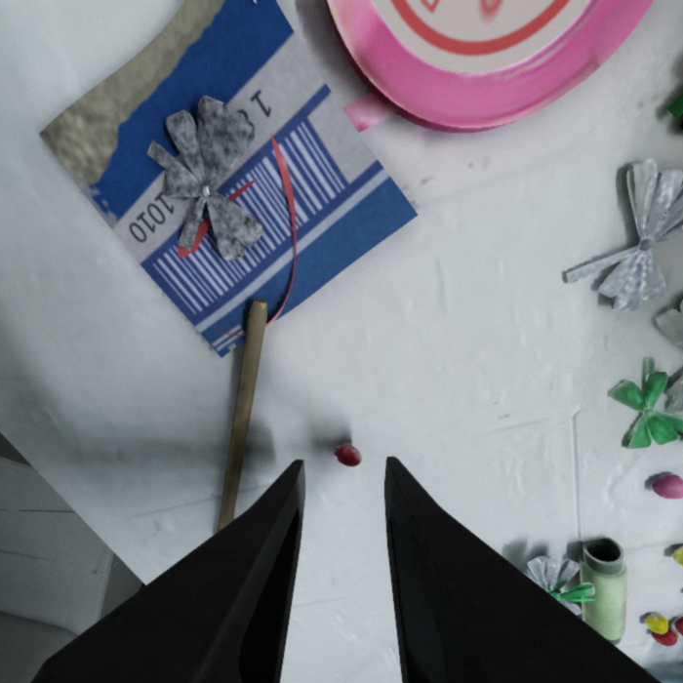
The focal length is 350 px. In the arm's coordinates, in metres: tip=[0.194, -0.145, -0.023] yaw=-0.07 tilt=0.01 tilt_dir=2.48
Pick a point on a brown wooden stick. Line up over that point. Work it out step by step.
Brown wooden stick: pixel (225, 516)
Spot straight below the gripper: (345, 450)
Error right in the picture ≈ -0.049 m
Error up in the picture ≈ -0.035 m
Picture right, in the arm's axes = (cos(yaw), sin(yaw)) = (cos(-0.07), sin(-0.07)) = (0.998, -0.070)
Picture up, in the arm's axes = (-sin(yaw), cos(yaw)) = (0.070, 0.998)
Move = error right * picture right + error up * picture up = -0.049 * (0.998, -0.070) + (-0.035) * (0.070, 0.998) = (-0.051, -0.032) m
Goal = tip + move = (0.194, -0.145) + (-0.051, -0.032) = (0.143, -0.177) m
Distance to move = sqrt((-0.051)^2 + (-0.032)^2) = 0.060 m
Lined up already (within 0.02 m)? 0.060 >= 0.02, so no
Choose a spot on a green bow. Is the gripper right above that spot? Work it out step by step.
Green bow: pixel (642, 434)
Spot straight below the gripper: (345, 450)
Error right in the picture ≈ 0.103 m
Error up in the picture ≈ 0.007 m
Picture right, in the arm's axes = (cos(yaw), sin(yaw)) = (cos(-0.07), sin(-0.07)) = (0.998, -0.070)
Picture up, in the arm's axes = (-sin(yaw), cos(yaw)) = (0.070, 0.998)
Move = error right * picture right + error up * picture up = 0.103 * (0.998, -0.070) + 0.007 * (0.070, 0.998) = (0.103, 0.000) m
Goal = tip + move = (0.194, -0.145) + (0.103, 0.000) = (0.297, -0.145) m
Distance to move = sqrt(0.103^2 + 0.000^2) = 0.103 m
Lined up (within 0.02 m)? 0.103 >= 0.02, so no
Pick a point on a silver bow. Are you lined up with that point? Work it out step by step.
Silver bow: pixel (203, 151)
Spot straight below the gripper: (345, 450)
Error right in the picture ≈ -0.034 m
Error up in the picture ≈ 0.090 m
Picture right, in the arm's axes = (cos(yaw), sin(yaw)) = (cos(-0.07), sin(-0.07)) = (0.998, -0.070)
Picture up, in the arm's axes = (-sin(yaw), cos(yaw)) = (0.070, 0.998)
Move = error right * picture right + error up * picture up = -0.034 * (0.998, -0.070) + 0.090 * (0.070, 0.998) = (-0.028, 0.092) m
Goal = tip + move = (0.194, -0.145) + (-0.028, 0.092) = (0.166, -0.053) m
Distance to move = sqrt((-0.028)^2 + 0.092^2) = 0.096 m
Lined up (within 0.02 m)? 0.096 >= 0.02, so no
